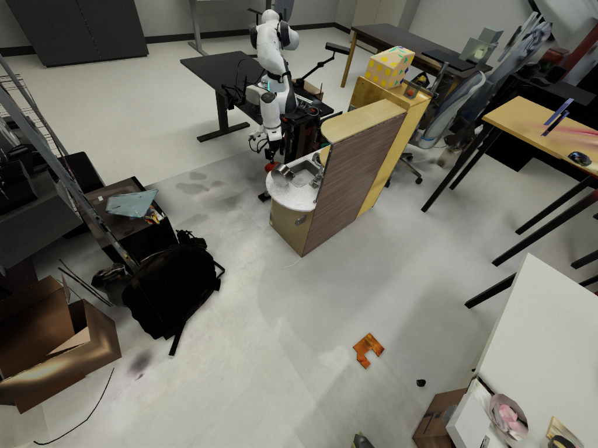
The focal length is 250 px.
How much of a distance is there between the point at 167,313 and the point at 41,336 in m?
0.489

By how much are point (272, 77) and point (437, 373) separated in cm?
215.5

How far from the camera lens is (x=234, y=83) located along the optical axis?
6.384 feet

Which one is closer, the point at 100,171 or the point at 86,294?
the point at 86,294

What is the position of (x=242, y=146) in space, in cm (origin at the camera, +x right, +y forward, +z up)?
(-58.4, 262.1, 80.2)

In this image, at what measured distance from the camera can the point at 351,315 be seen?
1661 millimetres

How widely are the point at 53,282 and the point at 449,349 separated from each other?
6.876ft

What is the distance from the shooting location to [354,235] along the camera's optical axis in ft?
6.850

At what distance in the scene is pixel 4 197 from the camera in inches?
34.18

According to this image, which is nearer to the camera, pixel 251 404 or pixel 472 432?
pixel 472 432

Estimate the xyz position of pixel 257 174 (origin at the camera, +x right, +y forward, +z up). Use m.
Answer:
(-0.395, 2.391, 0.472)

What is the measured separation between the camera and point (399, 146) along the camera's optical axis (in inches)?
67.80

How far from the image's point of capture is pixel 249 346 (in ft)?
4.802

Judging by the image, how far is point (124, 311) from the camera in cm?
148.9

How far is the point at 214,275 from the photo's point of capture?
64.19 inches

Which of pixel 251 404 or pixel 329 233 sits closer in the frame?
pixel 251 404

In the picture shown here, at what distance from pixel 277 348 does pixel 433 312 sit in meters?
1.104
